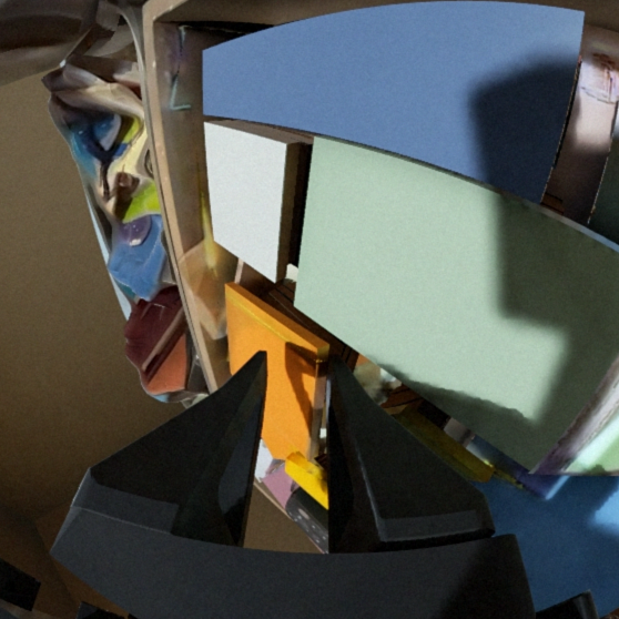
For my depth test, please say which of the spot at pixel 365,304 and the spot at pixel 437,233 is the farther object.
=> The spot at pixel 365,304
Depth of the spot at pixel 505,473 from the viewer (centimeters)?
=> 7.9 cm
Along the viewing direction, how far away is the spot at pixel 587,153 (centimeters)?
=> 6.6 cm
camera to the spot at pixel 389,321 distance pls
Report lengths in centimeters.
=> 8.7 cm
